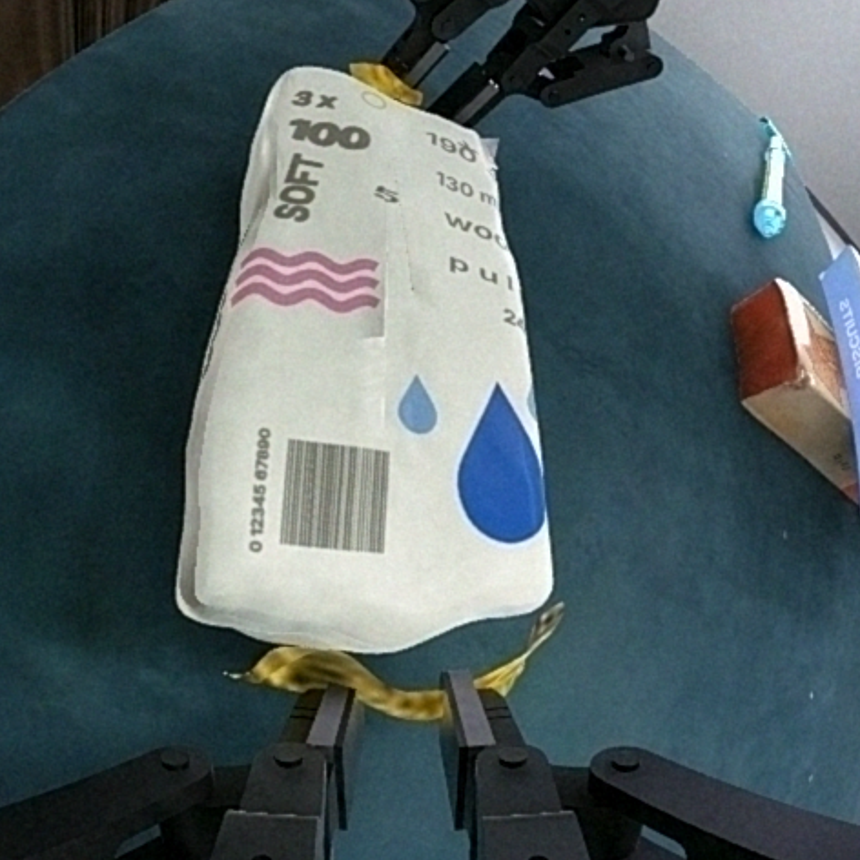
<question>For the cracker box at column 808, row 368, what's the left/right correction for the gripper?</question>
<answer>23.3 cm to the right</answer>
<question>If the end effector travels 22 cm straight along where it's pointed, does it stop short of the cracker box at column 808, row 368? Write 1 for yes and 0 for no.</question>
<answer>0</answer>
<question>What direction, left or right, puts the gripper in line with the spot at pixel column 565, row 66?</question>
<answer>Right</answer>
<question>Relative distance to fingertips: is the spot at pixel column 368, row 290 or the spot at pixel column 385, row 389 closer?</question>
<answer>The spot at pixel column 385, row 389</answer>
<question>Would moving the gripper 12 cm in its pointing direction leave it still before the spot at pixel column 565, row 66? Write 1 for yes and 0 for no.</question>
<answer>0</answer>
